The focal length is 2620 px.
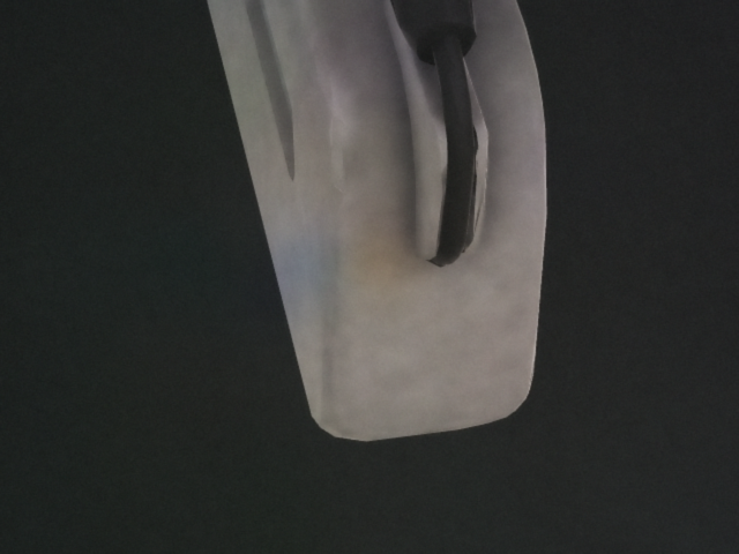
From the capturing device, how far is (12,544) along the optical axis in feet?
2.834

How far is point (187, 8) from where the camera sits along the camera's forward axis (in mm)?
1020

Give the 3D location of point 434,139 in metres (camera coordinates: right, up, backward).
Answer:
(0.009, 0.020, -0.372)

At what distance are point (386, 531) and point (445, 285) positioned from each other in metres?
0.476

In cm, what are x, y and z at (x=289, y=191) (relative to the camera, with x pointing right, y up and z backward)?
(-1.3, 1.4, -42.2)

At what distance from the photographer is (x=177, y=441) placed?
892 mm

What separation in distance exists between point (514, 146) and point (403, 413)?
0.178 ft

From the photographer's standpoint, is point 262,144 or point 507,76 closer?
point 507,76

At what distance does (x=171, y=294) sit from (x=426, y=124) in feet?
1.844

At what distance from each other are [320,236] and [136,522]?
1.596 feet

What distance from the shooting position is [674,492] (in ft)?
2.904

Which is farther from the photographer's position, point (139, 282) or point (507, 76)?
point (139, 282)

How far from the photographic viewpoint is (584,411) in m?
0.905

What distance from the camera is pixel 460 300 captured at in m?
0.406

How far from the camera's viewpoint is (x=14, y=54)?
1002 mm

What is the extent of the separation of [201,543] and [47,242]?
0.461ft

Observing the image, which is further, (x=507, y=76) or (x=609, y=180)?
(x=609, y=180)

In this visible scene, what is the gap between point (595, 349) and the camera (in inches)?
36.30

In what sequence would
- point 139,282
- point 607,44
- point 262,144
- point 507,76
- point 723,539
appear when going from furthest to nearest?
1. point 607,44
2. point 139,282
3. point 723,539
4. point 262,144
5. point 507,76

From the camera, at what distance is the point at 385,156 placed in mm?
387

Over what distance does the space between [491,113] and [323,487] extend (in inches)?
19.80

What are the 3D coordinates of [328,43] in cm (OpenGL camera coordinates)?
(-0.6, 3.5, -39.1)

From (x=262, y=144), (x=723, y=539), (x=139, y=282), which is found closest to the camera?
(x=262, y=144)
